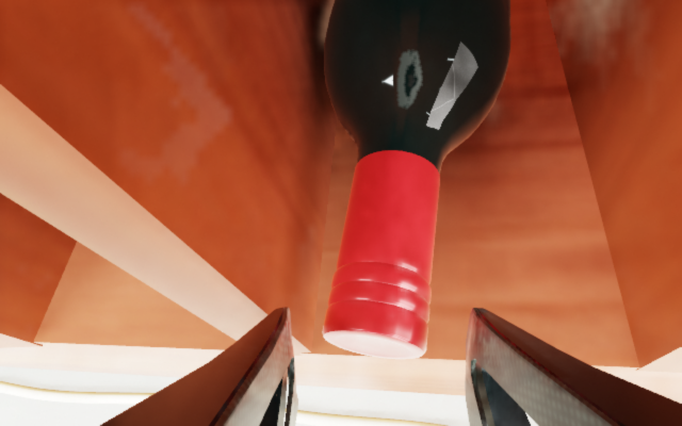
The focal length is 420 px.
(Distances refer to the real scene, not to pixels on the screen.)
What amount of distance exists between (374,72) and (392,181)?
3.7 centimetres

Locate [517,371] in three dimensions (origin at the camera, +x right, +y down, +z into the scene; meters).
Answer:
(0.030, 0.027, 0.072)

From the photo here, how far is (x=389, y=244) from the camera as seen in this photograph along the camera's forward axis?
11.0cm

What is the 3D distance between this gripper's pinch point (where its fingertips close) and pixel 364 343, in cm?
1.0

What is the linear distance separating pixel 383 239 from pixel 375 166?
24 mm

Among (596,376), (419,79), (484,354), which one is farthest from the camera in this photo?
(419,79)

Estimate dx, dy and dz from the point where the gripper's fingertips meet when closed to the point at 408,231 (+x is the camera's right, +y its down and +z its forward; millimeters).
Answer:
(9, -24, 11)

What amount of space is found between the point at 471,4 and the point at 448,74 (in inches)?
0.93

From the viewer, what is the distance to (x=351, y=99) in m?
0.14

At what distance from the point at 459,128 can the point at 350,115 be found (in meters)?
0.04

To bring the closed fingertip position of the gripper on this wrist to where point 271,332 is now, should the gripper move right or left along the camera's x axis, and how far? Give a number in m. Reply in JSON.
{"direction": "left", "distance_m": 0.022}

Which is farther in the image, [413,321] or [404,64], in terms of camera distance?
[404,64]

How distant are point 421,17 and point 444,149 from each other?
1.59 inches

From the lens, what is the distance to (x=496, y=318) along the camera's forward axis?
0.307 ft

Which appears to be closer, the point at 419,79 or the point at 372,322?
the point at 372,322

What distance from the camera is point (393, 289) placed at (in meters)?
0.10

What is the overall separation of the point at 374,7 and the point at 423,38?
20 mm

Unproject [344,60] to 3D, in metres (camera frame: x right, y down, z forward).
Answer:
(0.001, -0.050, 0.140)

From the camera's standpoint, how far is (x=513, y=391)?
0.07 metres

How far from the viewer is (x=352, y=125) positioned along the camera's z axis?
144mm

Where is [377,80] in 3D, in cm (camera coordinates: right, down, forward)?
(1.1, -4.1, 13.2)

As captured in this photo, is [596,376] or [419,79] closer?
[596,376]

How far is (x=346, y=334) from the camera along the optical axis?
104 mm

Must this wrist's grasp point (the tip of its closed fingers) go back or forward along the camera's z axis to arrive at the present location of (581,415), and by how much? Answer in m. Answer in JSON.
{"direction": "back", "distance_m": 0.048}

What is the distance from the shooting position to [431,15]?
128 mm

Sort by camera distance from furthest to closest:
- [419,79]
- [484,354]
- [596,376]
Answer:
1. [419,79]
2. [484,354]
3. [596,376]

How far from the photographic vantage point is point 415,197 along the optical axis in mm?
118
